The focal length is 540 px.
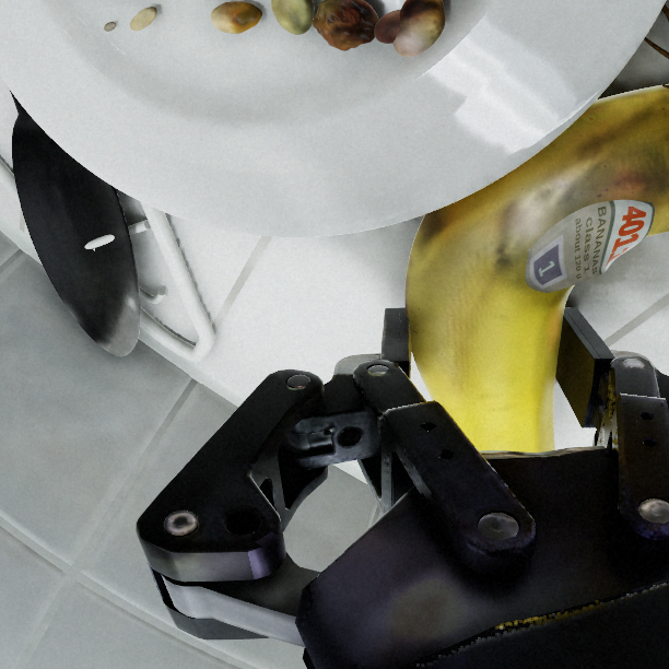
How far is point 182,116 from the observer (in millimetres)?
136

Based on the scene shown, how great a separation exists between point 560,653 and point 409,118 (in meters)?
0.107

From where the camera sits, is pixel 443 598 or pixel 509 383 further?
pixel 509 383

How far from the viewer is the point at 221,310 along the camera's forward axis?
0.220 meters

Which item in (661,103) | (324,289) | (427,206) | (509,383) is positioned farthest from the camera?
(324,289)

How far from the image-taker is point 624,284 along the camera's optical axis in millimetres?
147

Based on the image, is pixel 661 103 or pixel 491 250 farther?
pixel 491 250

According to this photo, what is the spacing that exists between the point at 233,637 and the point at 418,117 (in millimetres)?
113

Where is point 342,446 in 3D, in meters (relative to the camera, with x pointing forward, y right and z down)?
(0.125, 0.002, 0.026)

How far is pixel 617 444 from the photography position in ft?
0.290

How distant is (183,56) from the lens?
132mm

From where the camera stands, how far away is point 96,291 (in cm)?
22.5

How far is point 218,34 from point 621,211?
11.0 cm

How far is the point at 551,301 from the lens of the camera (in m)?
0.135

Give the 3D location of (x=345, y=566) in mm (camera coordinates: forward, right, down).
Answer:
(77, 1, 35)

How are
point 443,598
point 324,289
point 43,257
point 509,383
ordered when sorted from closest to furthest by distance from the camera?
1. point 443,598
2. point 509,383
3. point 324,289
4. point 43,257

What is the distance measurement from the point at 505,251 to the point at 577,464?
0.055 m

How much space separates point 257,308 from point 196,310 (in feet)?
0.088

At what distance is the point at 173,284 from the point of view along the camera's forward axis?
220 mm

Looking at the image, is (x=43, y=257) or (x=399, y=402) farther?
(x=43, y=257)

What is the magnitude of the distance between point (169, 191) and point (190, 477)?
0.294ft

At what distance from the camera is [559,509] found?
8.2cm

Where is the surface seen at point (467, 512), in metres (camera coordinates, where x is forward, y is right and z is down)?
(0.076, 0.019, 0.027)
